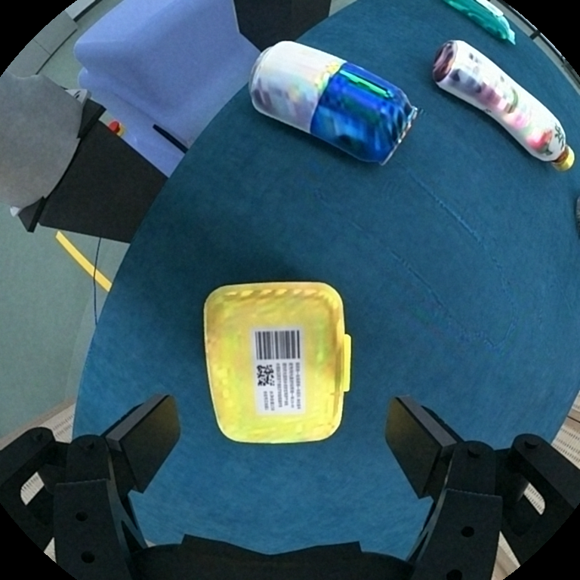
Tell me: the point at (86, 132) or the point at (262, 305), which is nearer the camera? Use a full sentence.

Between the point at (86, 132) and the point at (262, 305), the lens is nearest to the point at (262, 305).

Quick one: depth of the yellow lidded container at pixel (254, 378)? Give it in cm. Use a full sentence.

The distance from the camera to the yellow lidded container at pixel (254, 378) comes out to 11.6 centimeters.

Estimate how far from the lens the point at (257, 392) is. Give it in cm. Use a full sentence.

The point at (257, 392) appears at a camera distance of 11.6 centimeters.

